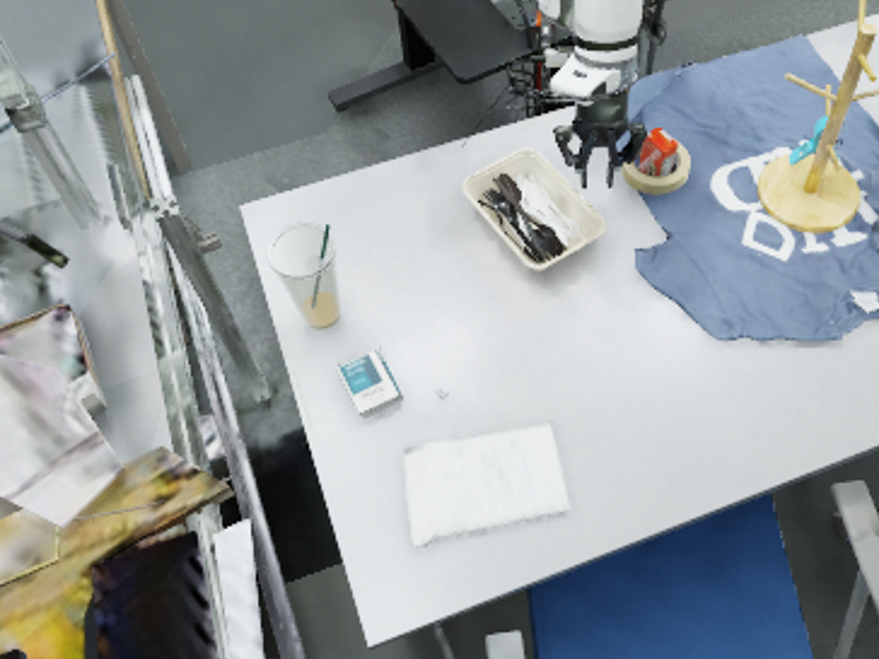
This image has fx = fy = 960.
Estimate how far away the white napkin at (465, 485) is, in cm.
130.8
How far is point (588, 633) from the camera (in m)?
1.48
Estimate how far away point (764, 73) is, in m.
1.75
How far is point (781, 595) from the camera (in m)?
1.50
